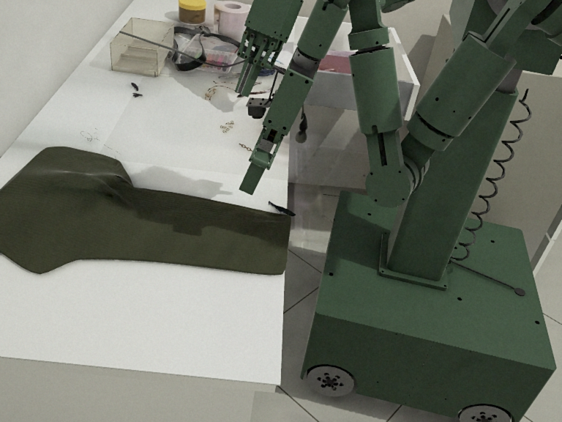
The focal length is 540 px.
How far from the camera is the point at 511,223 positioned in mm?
1797

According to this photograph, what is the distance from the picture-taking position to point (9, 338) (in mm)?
675

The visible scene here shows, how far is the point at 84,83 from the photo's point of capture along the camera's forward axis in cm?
124.0

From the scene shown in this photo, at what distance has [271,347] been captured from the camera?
71.2 centimetres

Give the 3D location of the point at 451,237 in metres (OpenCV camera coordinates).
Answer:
(0.417, 0.066, 1.328)

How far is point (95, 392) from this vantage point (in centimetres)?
69.1

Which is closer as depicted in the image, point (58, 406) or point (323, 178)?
point (58, 406)

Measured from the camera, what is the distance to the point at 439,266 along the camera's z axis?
4.549 ft

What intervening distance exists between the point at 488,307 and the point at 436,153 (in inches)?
17.78

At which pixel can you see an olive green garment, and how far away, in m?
[59,184], 0.894 m

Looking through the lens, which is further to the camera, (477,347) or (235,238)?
(477,347)

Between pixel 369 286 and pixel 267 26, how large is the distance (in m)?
0.683

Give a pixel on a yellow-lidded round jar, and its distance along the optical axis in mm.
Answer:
(189, 15), 1605 mm

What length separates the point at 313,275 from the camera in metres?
1.874

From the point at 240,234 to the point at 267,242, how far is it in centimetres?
4.6

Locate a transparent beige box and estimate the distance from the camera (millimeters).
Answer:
(126, 49), 1275 millimeters

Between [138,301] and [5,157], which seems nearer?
[138,301]

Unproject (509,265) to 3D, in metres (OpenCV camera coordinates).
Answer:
(0.644, 0.154, 1.525)

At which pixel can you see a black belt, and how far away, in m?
(205, 32), 1.474 m

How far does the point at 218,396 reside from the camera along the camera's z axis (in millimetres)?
689

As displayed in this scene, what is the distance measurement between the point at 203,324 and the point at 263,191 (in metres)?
0.330
